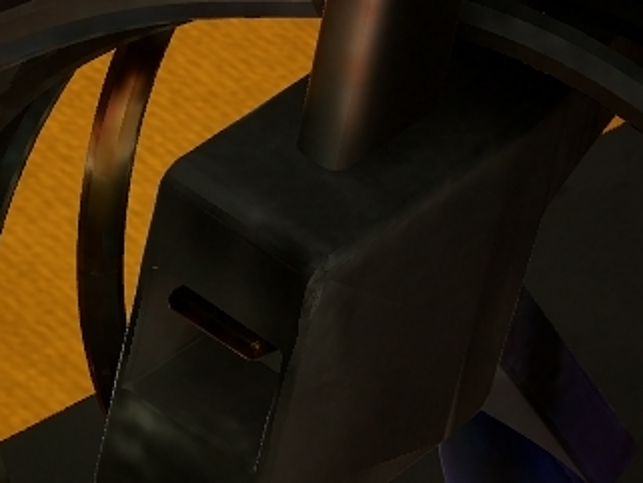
Question: Estimate, in the real 3D scene, the distance from pixel x=281, y=291 to pixel x=49, y=109. (in inches)
Answer: 3.4

Question: Work out which of pixel x=141, y=193 and pixel x=307, y=341 is closer to the camera.
Answer: pixel x=307, y=341

Question: Let me know the depth of pixel x=281, y=291. (in inches)
Answer: 16.8

Question: Does pixel x=49, y=109 lie farther from the camera than pixel x=87, y=97? True or false?
Answer: false

